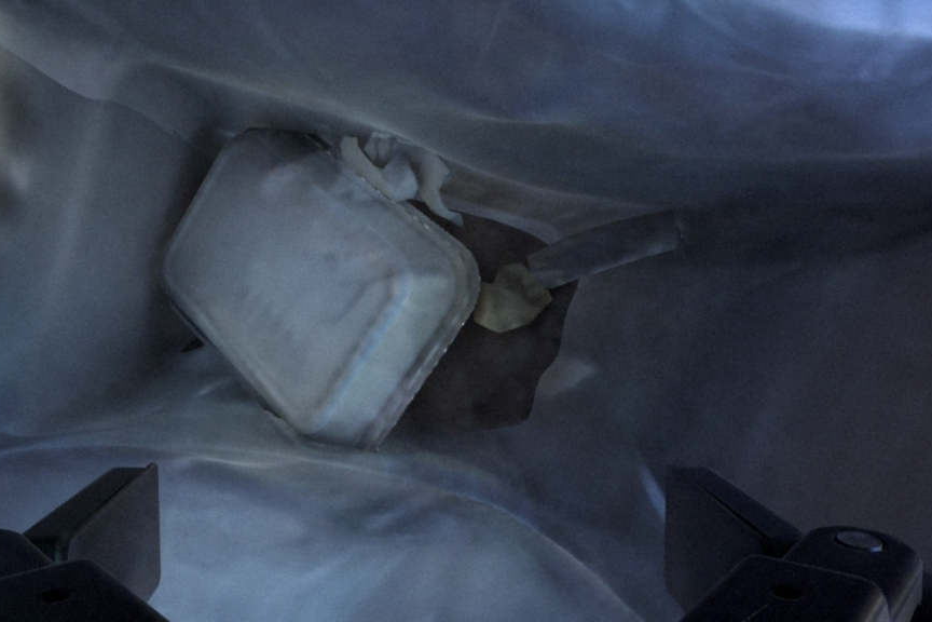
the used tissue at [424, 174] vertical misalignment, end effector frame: 9.5 cm up
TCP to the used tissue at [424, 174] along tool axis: 34.5 cm
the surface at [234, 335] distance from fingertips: 37.6 cm
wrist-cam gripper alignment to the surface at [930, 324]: 17.9 cm right; 2.2 cm up
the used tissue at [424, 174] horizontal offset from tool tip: 1.1 cm right
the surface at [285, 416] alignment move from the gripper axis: 7.3 cm left; 5.2 cm down
